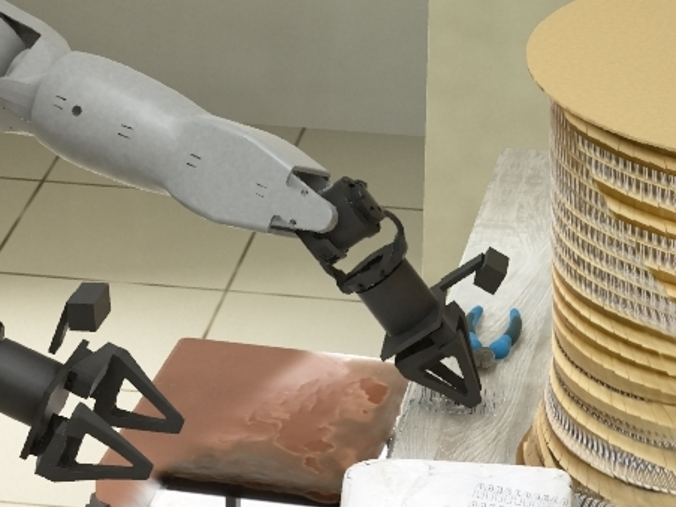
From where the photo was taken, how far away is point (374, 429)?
12.908 ft

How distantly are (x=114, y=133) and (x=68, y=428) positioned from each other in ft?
2.14

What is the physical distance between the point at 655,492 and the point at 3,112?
781 millimetres

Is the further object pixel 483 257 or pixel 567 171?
pixel 483 257

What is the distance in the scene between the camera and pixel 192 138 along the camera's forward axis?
357.6 cm

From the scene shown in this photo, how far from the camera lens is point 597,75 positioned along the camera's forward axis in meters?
3.30

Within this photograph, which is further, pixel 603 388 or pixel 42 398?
pixel 603 388

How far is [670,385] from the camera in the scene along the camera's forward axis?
3.25 m

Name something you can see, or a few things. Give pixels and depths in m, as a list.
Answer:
- blue handled pliers (500, 346): 3.721 m

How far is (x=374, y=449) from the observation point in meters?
3.90

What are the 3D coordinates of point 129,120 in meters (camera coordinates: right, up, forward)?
(-0.196, 0.125, 3.597)

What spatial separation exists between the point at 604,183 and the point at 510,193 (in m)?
0.88

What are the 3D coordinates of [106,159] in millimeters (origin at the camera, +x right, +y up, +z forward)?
(-218, 89, 3614)

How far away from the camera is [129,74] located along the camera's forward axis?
363.4 cm

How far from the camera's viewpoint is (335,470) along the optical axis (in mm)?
3848

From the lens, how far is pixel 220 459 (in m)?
3.87

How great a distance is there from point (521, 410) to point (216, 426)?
0.43 meters

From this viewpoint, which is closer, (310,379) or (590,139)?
(590,139)
